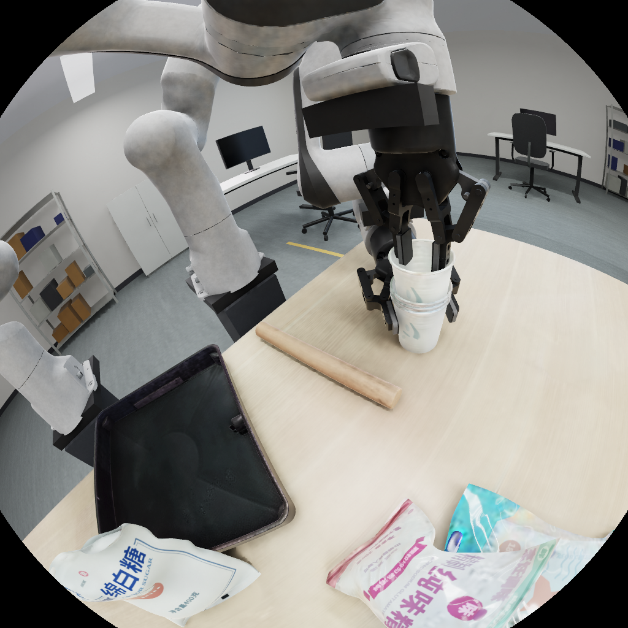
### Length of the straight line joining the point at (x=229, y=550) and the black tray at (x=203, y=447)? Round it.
5 inches.

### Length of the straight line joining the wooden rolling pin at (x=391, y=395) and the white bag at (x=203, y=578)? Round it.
10 inches.

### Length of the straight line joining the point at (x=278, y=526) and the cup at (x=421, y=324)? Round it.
10 inches.

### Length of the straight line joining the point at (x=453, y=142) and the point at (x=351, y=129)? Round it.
4 inches.

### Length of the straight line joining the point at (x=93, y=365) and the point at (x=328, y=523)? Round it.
24 inches.

